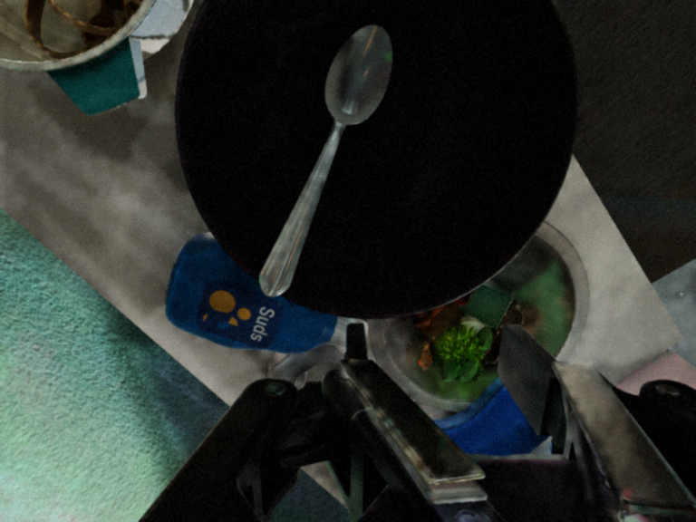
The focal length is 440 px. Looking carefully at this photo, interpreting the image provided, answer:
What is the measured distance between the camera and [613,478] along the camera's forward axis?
0.229 ft

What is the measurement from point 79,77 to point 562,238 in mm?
294

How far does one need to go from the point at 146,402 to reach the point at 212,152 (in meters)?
0.455

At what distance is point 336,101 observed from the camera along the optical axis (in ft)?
0.739

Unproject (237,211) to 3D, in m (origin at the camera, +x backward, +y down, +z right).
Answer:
(-0.219, -0.025, -0.055)

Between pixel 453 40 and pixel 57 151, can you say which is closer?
pixel 453 40

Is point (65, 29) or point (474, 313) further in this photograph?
point (474, 313)

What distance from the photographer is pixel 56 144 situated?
0.868 ft

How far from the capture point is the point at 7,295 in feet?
1.653

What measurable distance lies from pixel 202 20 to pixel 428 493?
6.94 inches

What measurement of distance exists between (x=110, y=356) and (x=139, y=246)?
13.12 inches

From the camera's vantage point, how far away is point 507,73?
0.714ft

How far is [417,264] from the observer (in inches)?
9.60

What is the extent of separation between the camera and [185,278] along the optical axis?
258mm

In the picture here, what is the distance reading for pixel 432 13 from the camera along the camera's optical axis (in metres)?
0.218

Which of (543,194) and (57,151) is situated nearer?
(543,194)

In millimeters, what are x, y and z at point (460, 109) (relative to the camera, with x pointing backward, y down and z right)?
(-242, -83, 62)

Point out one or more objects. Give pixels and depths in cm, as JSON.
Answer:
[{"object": "green cube", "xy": [488, 302], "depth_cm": 35.9}, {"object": "spoon", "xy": [356, 93], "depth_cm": 23.1}, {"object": "brown curled strip", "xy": [64, 15], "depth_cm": 17.4}]
